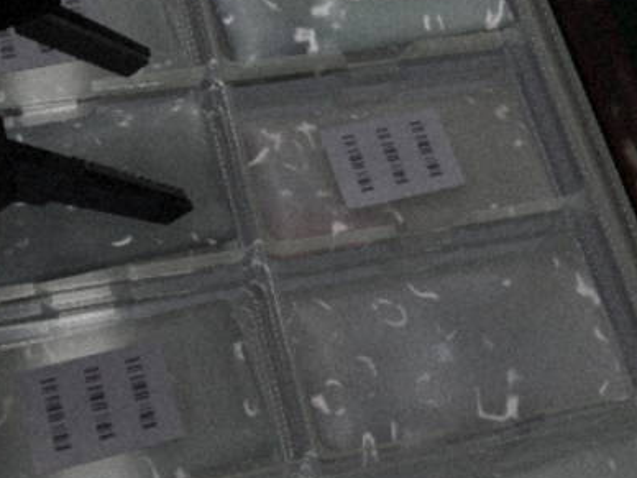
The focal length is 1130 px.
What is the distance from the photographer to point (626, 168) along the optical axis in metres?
0.527

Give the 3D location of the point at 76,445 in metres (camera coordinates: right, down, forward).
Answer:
(-0.082, 0.070, 0.385)

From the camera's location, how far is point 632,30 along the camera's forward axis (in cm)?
56.6

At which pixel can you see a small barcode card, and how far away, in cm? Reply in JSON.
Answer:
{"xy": [389, 161], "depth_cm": 45.4}

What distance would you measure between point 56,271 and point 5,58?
0.099m

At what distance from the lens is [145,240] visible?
16.11 inches

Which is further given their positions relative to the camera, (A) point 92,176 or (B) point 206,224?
(B) point 206,224

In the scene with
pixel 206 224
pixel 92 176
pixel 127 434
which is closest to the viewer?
pixel 92 176

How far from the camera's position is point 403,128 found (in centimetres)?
46.2

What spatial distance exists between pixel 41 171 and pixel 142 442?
115 mm

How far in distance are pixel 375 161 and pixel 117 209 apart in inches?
5.11

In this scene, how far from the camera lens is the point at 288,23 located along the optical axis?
459 millimetres

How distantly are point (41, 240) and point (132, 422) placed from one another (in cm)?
7.2

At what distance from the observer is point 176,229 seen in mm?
413

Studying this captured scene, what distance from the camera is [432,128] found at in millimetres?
464

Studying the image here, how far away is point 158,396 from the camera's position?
397 mm

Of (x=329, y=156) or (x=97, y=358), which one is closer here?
(x=97, y=358)

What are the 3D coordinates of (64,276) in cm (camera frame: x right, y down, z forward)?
(-9.1, 1.4, 40.3)
